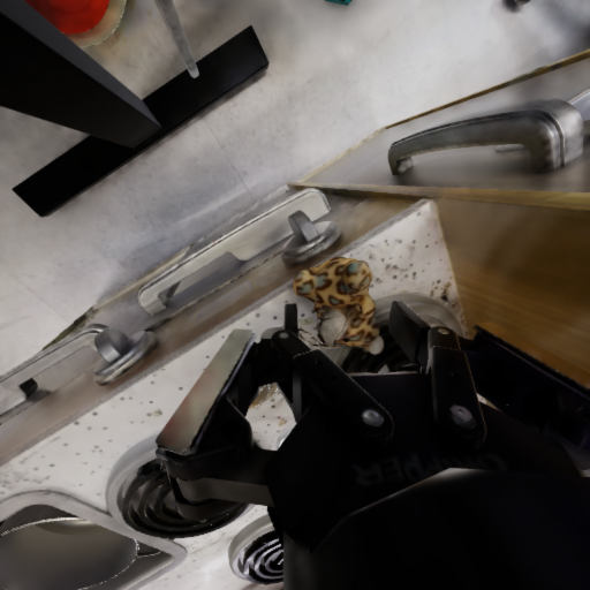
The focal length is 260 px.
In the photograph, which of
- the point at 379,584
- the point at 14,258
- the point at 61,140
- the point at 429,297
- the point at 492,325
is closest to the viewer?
the point at 379,584

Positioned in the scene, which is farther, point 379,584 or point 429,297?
point 429,297

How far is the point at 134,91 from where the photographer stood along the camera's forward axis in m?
0.543

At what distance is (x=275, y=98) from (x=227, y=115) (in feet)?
0.395

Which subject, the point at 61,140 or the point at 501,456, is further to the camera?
the point at 61,140

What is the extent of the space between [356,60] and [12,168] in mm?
807

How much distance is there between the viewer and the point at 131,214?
63.3 centimetres

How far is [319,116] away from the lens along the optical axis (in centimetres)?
63.0

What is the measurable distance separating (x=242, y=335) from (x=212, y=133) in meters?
0.652

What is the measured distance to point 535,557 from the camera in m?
0.029

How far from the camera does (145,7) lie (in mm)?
498

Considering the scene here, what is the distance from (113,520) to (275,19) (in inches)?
33.66

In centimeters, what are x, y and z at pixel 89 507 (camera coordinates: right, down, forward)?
(-17.3, 17.8, 21.4)

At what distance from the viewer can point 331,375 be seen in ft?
0.284

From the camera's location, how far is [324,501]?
0.057 m

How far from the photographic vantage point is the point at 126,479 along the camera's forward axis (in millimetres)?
205

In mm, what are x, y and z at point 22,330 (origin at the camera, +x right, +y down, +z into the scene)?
(-735, 95, 689)
